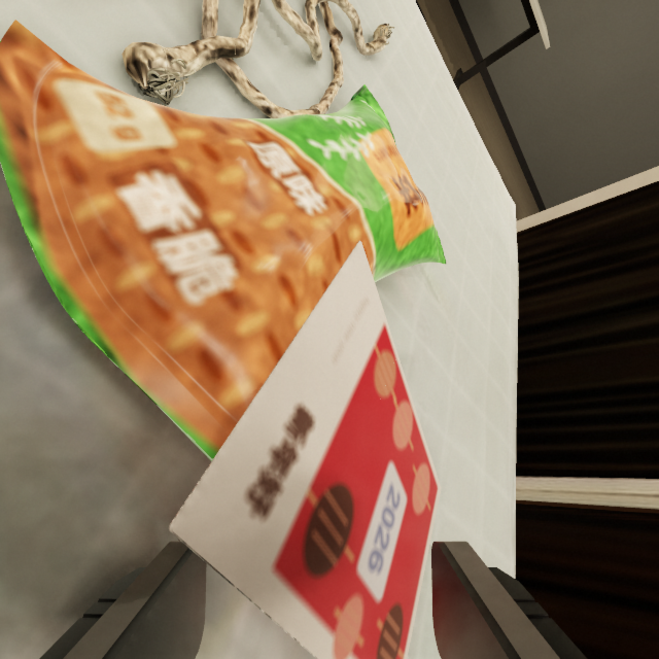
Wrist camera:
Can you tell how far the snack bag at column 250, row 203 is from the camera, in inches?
3.6 inches.

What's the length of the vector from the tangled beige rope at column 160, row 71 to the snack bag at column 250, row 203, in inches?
2.8 inches.

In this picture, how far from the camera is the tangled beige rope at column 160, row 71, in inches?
4.8 inches.

